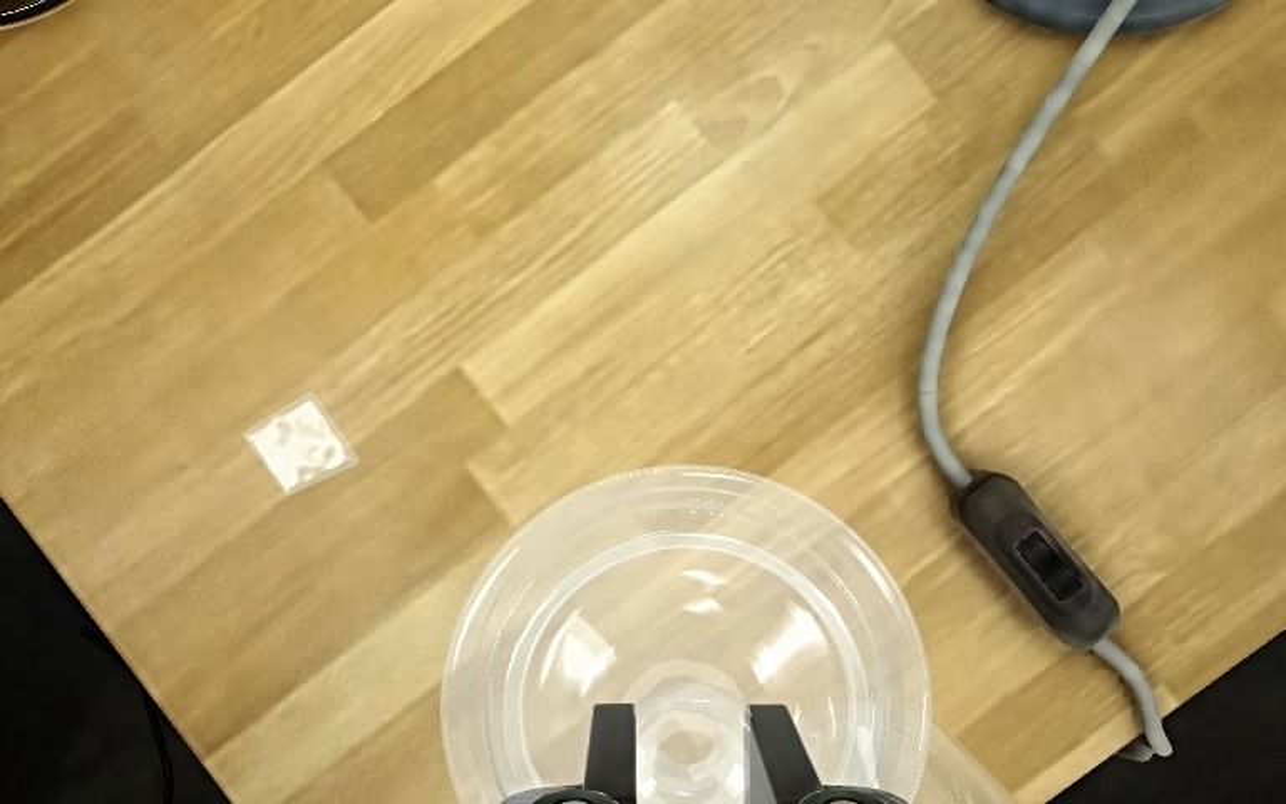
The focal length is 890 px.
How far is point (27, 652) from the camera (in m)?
1.046
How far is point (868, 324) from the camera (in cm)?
29.3
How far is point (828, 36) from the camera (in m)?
0.291
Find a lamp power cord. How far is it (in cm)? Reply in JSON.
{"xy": [1059, 91], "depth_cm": 26.5}
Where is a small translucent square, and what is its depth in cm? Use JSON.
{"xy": [310, 459], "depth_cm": 29.2}
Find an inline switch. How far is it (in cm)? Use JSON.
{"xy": [987, 508], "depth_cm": 27.6}
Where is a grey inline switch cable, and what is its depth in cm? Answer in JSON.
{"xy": [1112, 652], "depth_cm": 28.5}
